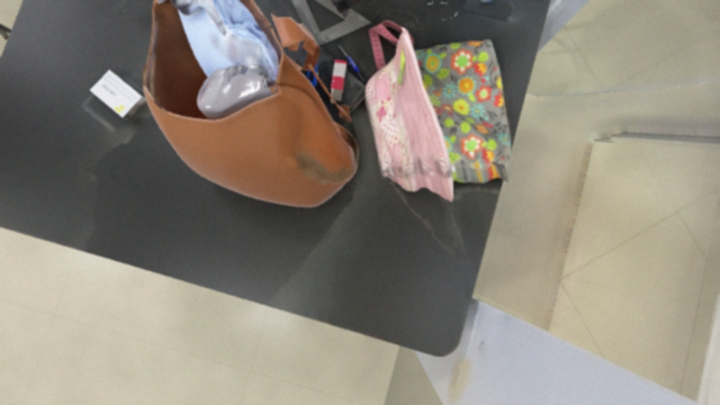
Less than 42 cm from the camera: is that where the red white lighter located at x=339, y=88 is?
No
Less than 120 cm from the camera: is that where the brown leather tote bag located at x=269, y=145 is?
Yes
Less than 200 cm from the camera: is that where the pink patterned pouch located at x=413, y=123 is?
Yes
